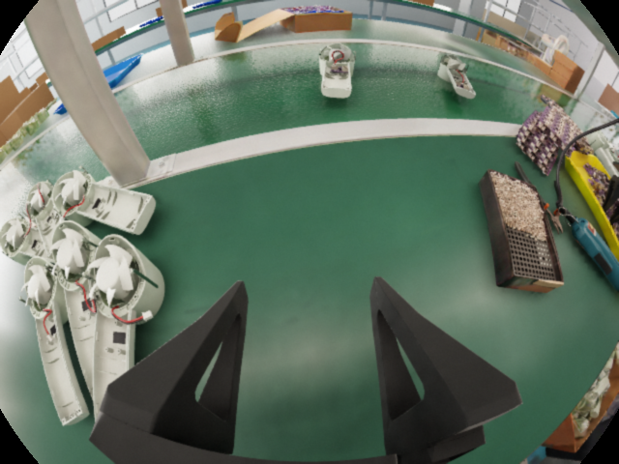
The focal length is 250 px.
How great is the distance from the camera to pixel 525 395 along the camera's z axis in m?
0.126

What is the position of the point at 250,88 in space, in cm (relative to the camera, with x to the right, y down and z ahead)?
(-10.3, -24.8, 36.5)

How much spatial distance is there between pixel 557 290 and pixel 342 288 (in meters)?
0.263

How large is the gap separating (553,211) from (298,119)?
0.400 m

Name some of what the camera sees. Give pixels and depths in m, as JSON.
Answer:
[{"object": "white handheld fan", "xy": [119, 261], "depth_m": 0.154}, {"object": "blue electric screwdriver", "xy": [585, 229], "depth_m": 0.181}, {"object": "black screw tray", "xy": [515, 265], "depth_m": 0.176}]

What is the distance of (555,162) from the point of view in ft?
0.958

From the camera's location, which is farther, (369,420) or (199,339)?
(369,420)

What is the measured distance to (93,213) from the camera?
0.676ft

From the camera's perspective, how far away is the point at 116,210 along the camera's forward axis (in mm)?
209

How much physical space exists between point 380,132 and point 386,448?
0.314 meters

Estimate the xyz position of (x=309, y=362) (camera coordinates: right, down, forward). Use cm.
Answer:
(0.0, 9.5, 16.2)

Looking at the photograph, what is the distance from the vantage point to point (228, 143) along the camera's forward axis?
0.923ft

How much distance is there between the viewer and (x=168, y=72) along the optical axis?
0.465m

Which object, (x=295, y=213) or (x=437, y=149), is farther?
(x=437, y=149)

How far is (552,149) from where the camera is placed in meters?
0.236

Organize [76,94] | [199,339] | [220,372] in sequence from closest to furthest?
[199,339] < [220,372] < [76,94]

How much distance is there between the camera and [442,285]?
0.619 ft

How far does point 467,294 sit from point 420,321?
0.158 metres
